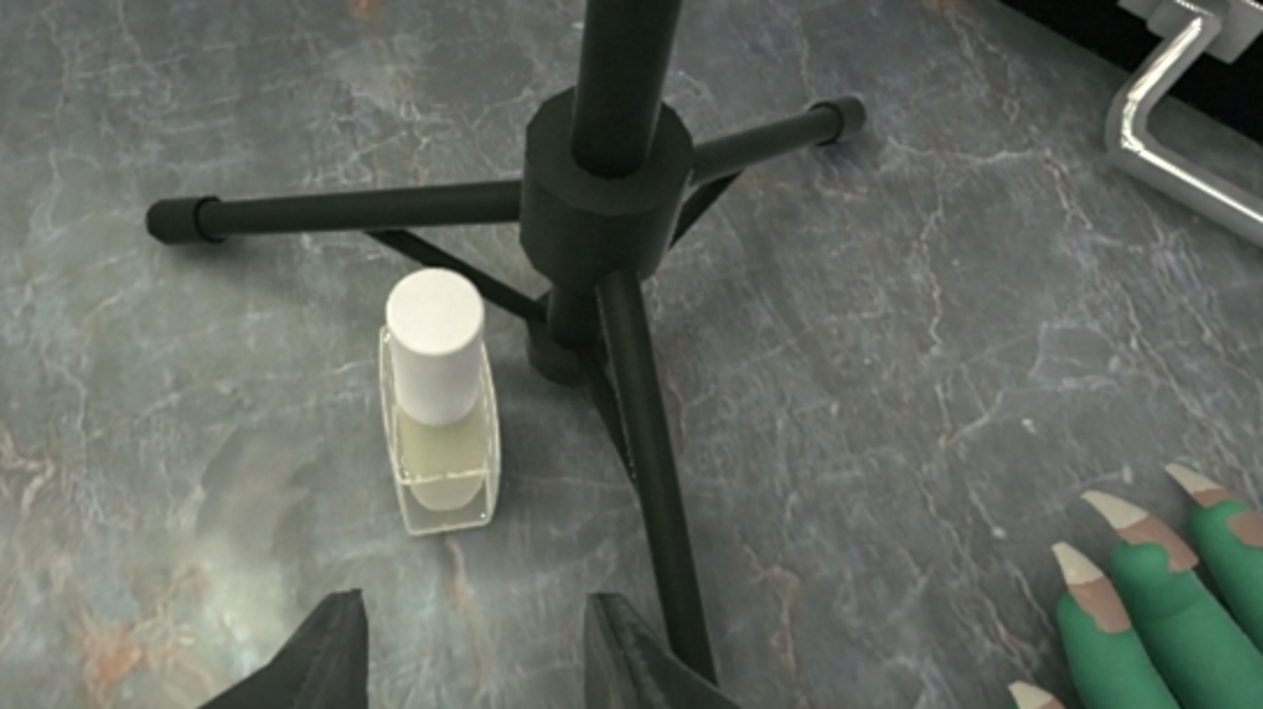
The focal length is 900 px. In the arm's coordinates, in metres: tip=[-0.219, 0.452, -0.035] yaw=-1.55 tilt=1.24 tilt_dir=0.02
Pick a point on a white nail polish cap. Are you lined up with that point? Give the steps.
White nail polish cap: at (436, 304)
Spot straight below the gripper: (477, 640)
Gap right in the picture ≈ -0.007 m
Gap up in the picture ≈ 0.039 m
Picture right, in the arm's axes = (cos(yaw), sin(yaw)) = (cos(-1.55), sin(-1.55)) = (0.021, -1.000)
Picture up, in the arm's axes = (-sin(yaw), cos(yaw)) = (1.000, 0.021)
Move = gap right * picture right + gap up * picture up = -0.007 * (0.021, -1.000) + 0.039 * (1.000, 0.021) = (0.039, 0.008) m
Goal = tip + move = (-0.219, 0.452) + (0.039, 0.008) = (-0.180, 0.460) m
Distance to move = sqrt(0.039^2 + 0.008^2) = 0.040 m
Lined up (within 0.02 m)? 0.040 >= 0.02, so no
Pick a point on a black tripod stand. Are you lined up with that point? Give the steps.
Black tripod stand: at (626, 200)
Spot straight below the gripper: (477, 640)
Gap right in the picture ≈ 0.022 m
Gap up in the picture ≈ 0.054 m
Picture right, in the arm's axes = (cos(yaw), sin(yaw)) = (cos(-1.55), sin(-1.55)) = (0.021, -1.000)
Picture up, in the arm's axes = (-sin(yaw), cos(yaw)) = (1.000, 0.021)
Move = gap right * picture right + gap up * picture up = 0.022 * (0.021, -1.000) + 0.054 * (1.000, 0.021) = (0.054, -0.021) m
Goal = tip + move = (-0.219, 0.452) + (0.054, -0.021) = (-0.165, 0.431) m
Distance to move = sqrt(0.054^2 + (-0.021)^2) = 0.058 m
Lined up (within 0.02 m)? 0.058 >= 0.02, so no
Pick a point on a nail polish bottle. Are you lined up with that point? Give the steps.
Nail polish bottle: at (462, 496)
Spot straight below the gripper: (477, 640)
Gap right in the picture ≈ -0.004 m
Gap up in the picture ≈ 0.023 m
Picture right, in the arm's axes = (cos(yaw), sin(yaw)) = (cos(-1.55), sin(-1.55)) = (0.021, -1.000)
Picture up, in the arm's axes = (-sin(yaw), cos(yaw)) = (1.000, 0.021)
Move = gap right * picture right + gap up * picture up = -0.004 * (0.021, -1.000) + 0.023 * (1.000, 0.021) = (0.023, 0.004) m
Goal = tip + move = (-0.219, 0.452) + (0.023, 0.004) = (-0.196, 0.456) m
Distance to move = sqrt(0.023^2 + 0.004^2) = 0.023 m
Lined up (within 0.02 m)? 0.023 >= 0.02, so no
